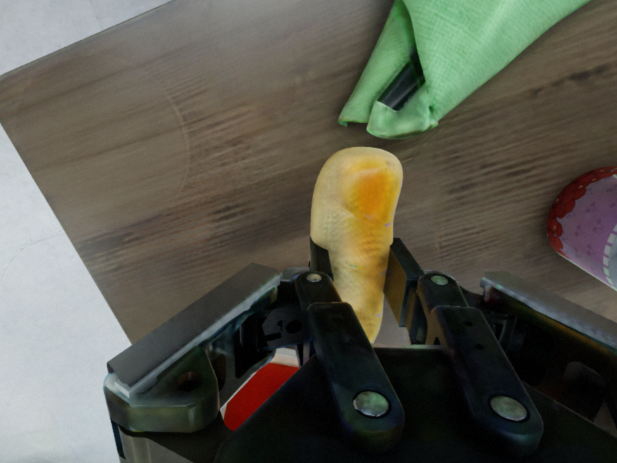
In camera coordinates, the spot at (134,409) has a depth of seven centimetres.
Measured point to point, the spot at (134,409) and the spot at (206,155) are eighteen centimetres apart.
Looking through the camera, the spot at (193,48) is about twenty-one centimetres away.
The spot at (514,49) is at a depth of twenty centimetres.
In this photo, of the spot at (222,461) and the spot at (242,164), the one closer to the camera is the spot at (222,461).
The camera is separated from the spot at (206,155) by twenty-three centimetres.
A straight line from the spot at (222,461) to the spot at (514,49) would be twenty-two centimetres long.
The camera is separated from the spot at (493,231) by twenty-six centimetres.
